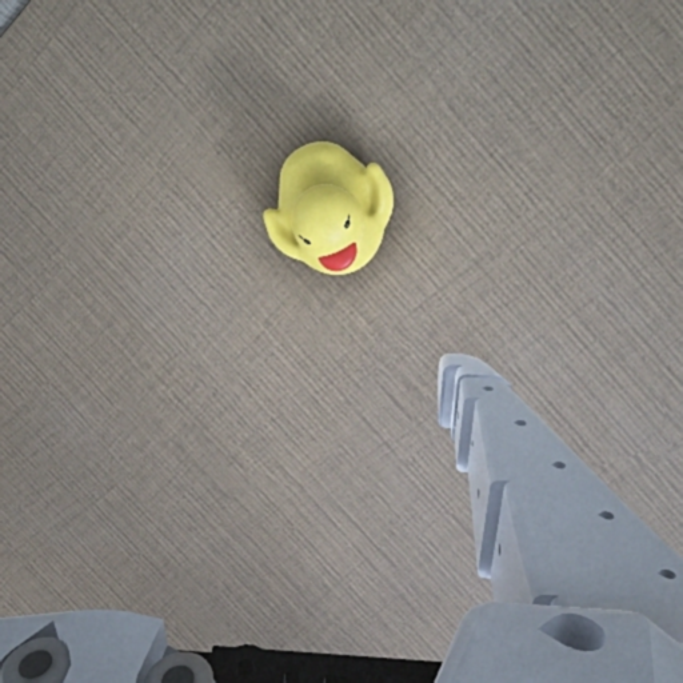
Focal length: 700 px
Prompt: If I drew a straight line from the spot at pixel (460, 156) to the yellow duck at (351, 200), how long would it be?
Response: 3.7 centimetres

Prompt: Tell which is farther away: the spot at pixel (460, 156) or the spot at pixel (34, 395).
Response: the spot at pixel (34, 395)

Prompt: What's the camera depth reading for the spot at pixel (30, 195)?
Response: 20.3 centimetres

Prompt: please estimate depth for the yellow duck at (351, 200)
Response: 16.8 centimetres

Prompt: The spot at pixel (207, 314) and the spot at pixel (611, 84): which one is nearer to the camera?
Response: the spot at pixel (611, 84)

Prompt: So how far is the spot at pixel (30, 195) from the spot at pixel (34, 395)?
Response: 6.1 centimetres

